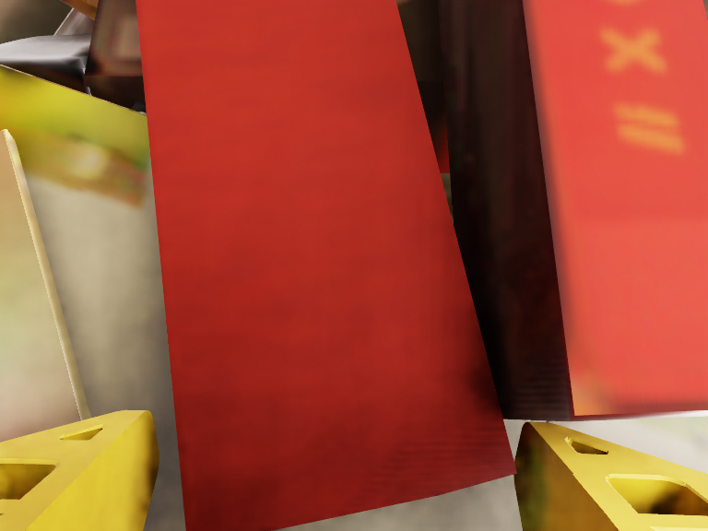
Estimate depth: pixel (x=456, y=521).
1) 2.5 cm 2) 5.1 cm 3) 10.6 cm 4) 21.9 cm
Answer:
3
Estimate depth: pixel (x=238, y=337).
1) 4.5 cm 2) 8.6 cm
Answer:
2
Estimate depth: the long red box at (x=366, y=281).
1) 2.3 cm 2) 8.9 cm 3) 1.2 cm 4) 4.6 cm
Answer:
2
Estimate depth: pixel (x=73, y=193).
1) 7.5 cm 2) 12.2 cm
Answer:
2
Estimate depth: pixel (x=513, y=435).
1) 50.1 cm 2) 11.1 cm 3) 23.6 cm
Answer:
2
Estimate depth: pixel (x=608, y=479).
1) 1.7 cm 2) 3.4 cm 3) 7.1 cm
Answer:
3
